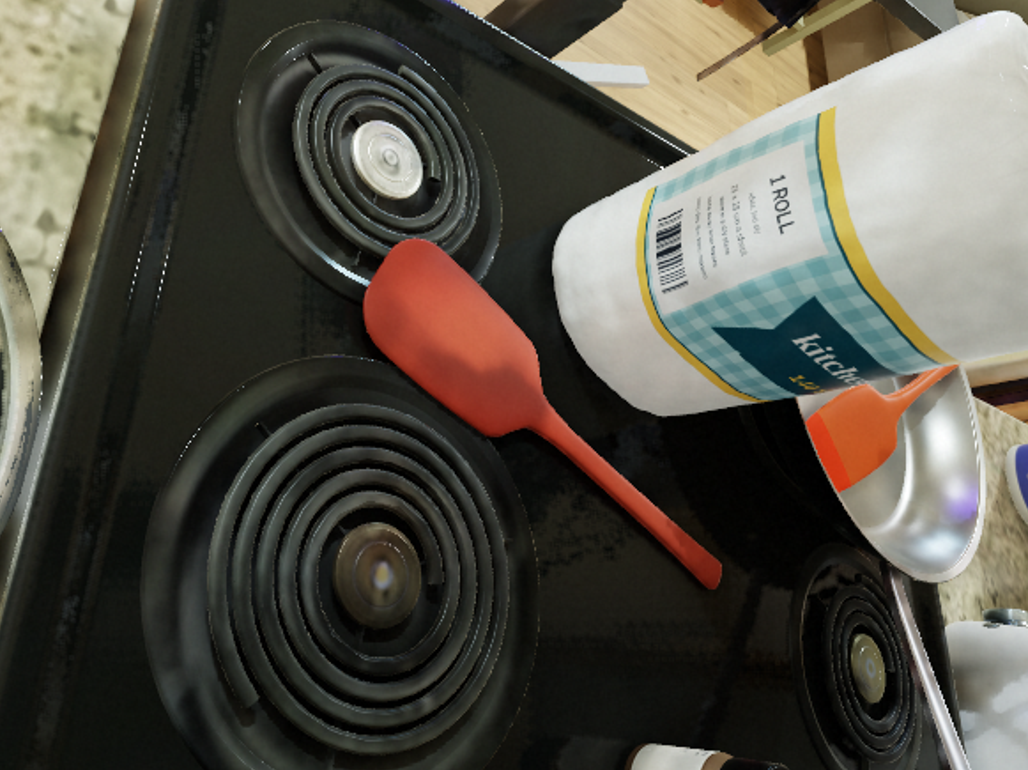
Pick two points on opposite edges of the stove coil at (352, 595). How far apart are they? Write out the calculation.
Real size ~ 15.5 cm
Edges: (295, 726), (428, 425)
Apparent size = sqrt((428 - 295)**2 + (726 - 425)**2) = 329 px
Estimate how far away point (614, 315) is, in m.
0.530
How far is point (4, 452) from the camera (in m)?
0.379
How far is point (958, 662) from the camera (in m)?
0.776
